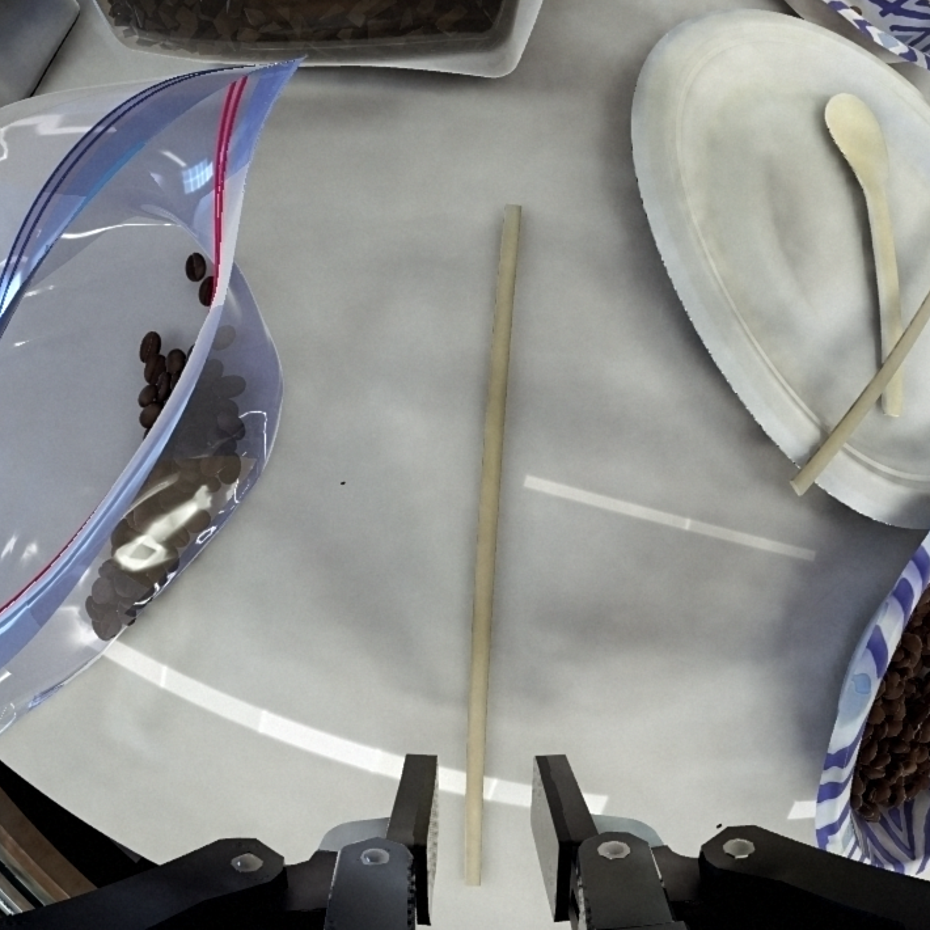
What's the forward offset of the spoon from the fingertips along the tool axis?
about 2.6cm

What's the forward offset of the wooden stir stick at (476,794) from the fingertips along the tool axis?
about 3.0cm

What's the forward offset of the spot at (790,586) from the fingertips along the tool axis?
about 3.4cm

What's the forward offset of the spot at (863,567) from the fingertips along the tool axis?
about 3.5cm

